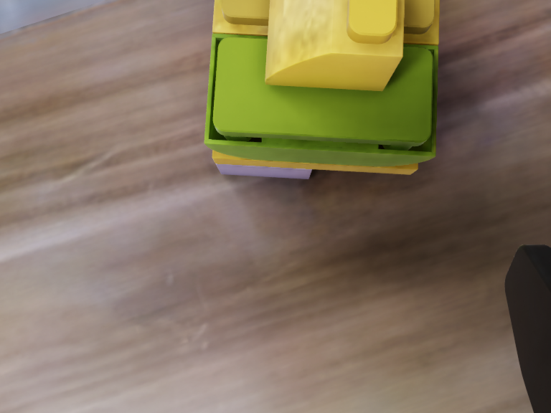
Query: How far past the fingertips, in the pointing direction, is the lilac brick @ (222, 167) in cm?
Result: About 8.6 centimeters.
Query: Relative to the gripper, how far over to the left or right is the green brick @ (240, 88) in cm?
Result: Left: 0.5 centimeters.
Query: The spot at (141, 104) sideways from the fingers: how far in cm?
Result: Left: 4.4 centimeters.
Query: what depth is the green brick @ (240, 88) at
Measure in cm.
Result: About 15.2 centimeters.
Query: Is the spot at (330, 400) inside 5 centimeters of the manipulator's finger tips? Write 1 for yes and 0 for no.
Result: 0
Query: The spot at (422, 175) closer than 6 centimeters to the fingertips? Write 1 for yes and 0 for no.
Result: 0
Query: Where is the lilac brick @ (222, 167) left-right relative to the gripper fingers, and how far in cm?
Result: Left: 1.3 centimeters.
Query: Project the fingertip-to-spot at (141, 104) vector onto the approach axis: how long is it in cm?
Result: About 11.6 centimeters.
